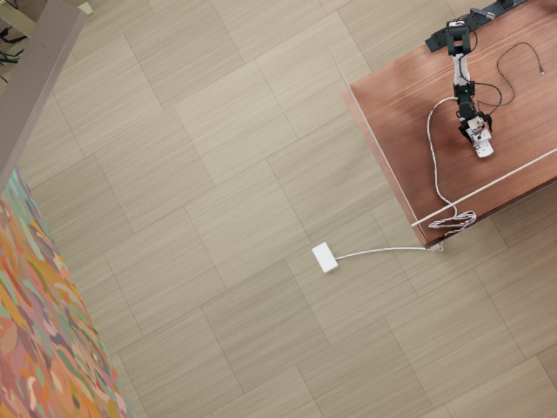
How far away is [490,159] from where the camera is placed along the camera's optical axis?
443.3 centimetres

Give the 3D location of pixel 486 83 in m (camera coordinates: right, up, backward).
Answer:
(0.906, 0.549, -4.483)

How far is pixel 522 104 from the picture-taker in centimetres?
443.8

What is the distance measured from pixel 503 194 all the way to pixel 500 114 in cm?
35.1

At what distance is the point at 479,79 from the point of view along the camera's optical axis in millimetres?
4491

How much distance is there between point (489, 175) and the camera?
4424 mm

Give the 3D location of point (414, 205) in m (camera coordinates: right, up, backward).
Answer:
(0.593, 0.017, -4.472)

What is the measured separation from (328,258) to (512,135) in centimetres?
123.8

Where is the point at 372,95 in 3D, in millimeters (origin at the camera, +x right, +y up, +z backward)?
(417, 506, -4579)

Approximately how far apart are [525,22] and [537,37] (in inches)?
3.37

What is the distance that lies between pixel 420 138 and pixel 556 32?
2.423 ft

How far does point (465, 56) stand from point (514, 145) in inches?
20.44

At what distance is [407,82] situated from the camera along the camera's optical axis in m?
4.55

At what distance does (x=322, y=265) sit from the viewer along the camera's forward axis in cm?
523.2

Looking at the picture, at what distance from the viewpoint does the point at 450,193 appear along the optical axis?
4447 mm

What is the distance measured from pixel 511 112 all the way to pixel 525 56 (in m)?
0.26

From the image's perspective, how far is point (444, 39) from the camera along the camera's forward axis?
4518 mm

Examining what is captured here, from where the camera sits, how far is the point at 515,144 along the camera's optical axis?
442.1 cm
